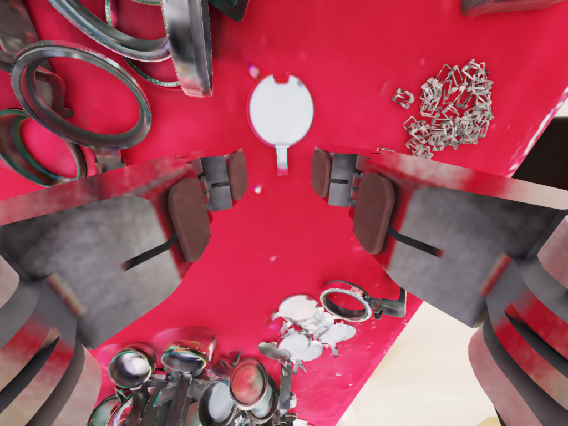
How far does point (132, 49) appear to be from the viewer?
0.12 metres

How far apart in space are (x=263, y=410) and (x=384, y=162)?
1.570 feet

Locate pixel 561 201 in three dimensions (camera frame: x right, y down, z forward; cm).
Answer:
(5.6, -0.2, 3.6)

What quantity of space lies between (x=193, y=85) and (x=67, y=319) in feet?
0.38

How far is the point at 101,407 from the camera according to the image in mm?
364

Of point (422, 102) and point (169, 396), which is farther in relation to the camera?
point (169, 396)

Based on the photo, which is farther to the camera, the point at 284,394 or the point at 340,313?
the point at 284,394

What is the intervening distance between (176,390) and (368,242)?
0.41 meters

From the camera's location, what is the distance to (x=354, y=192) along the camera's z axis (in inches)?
3.92

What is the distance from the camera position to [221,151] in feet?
0.39

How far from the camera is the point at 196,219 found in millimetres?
69

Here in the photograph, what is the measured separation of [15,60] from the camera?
10.2 cm

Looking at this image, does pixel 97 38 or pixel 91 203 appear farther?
pixel 97 38

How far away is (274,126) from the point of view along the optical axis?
16.6 cm

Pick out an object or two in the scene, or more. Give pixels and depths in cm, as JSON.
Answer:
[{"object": "metal lid", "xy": [285, 345], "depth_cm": 30.0}, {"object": "round flat disc", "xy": [278, 121], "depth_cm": 16.5}]

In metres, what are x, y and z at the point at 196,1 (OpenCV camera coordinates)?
(-0.038, -0.092, 0.078)

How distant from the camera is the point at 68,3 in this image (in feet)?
0.35
